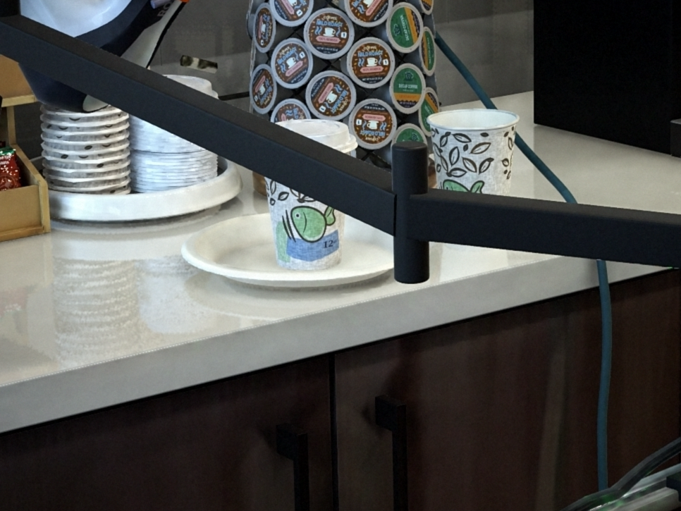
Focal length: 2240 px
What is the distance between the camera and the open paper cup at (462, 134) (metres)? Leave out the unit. 2.08
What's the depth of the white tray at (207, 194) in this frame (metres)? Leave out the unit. 2.23
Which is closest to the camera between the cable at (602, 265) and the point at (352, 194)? point at (352, 194)
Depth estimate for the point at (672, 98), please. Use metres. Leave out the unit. 2.43
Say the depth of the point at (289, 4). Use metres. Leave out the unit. 2.23
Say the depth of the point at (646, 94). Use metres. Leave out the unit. 2.46
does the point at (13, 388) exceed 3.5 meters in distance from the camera No
